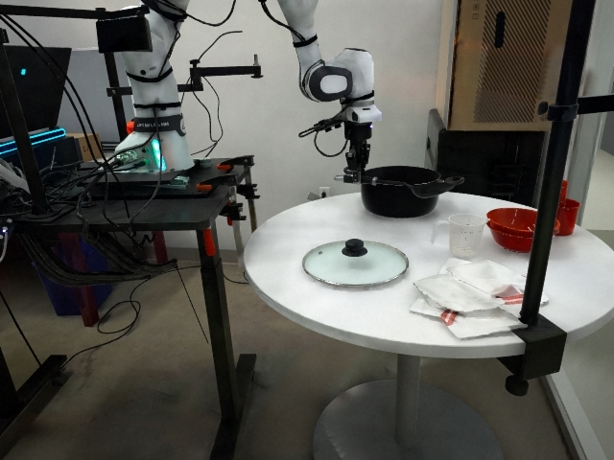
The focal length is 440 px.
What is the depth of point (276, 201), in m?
2.54
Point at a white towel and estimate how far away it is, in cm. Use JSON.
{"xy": [468, 298], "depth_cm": 80.8}
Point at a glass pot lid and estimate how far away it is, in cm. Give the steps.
Position in the image: (363, 260)
Opposite edges: (302, 263), (408, 263)
Apparent size = 408 − 302 = 106 px
Real size ≈ 24.3 cm
Distance from the camera = focal length × real size ÷ apparent size = 440 × 24.3 ÷ 106 = 100.9 cm
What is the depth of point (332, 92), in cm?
109.8
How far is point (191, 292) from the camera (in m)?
2.43
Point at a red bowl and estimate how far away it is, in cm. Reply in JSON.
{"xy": [521, 247], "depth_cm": 102.9}
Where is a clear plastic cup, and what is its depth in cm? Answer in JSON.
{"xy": [470, 227], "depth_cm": 99.9}
